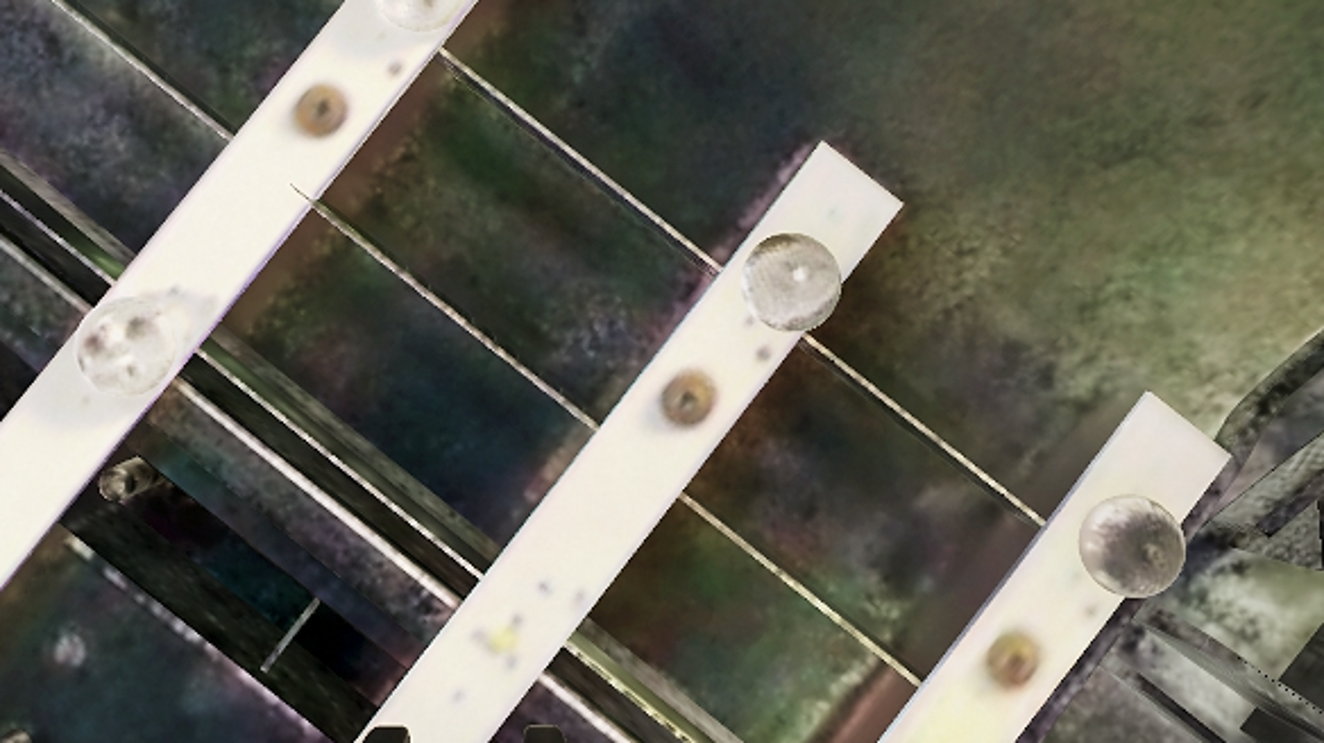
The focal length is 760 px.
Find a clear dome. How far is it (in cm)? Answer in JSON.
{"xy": [1139, 560], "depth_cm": 11.4}
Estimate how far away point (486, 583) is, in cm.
12.1
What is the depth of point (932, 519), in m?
0.132
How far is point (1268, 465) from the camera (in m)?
0.126
